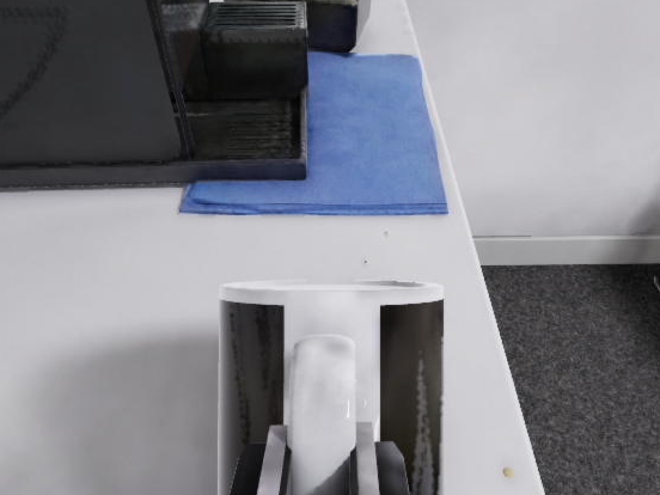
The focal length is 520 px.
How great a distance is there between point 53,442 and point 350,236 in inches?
8.46

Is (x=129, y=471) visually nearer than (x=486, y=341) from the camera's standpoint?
Yes

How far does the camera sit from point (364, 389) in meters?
0.167

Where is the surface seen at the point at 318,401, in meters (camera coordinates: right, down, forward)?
(-0.003, 0.038, 0.130)

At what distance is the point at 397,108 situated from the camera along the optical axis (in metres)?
0.482

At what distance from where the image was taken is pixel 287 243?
14.49 inches

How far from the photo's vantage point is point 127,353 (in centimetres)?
30.6

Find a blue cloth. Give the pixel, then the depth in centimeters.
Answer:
(370, 115), 47.4 centimeters

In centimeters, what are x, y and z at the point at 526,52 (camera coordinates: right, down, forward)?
(42.0, -41.6, 110.6)

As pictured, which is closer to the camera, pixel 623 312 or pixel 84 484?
pixel 84 484

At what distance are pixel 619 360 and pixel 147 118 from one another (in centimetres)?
135.1

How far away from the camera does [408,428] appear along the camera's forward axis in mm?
173

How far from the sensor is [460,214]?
0.387 meters

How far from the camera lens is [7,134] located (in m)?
0.376

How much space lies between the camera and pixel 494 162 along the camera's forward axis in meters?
1.311

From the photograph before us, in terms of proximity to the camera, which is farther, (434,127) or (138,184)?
(434,127)

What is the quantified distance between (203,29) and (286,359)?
0.350 m

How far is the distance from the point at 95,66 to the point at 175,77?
50 millimetres
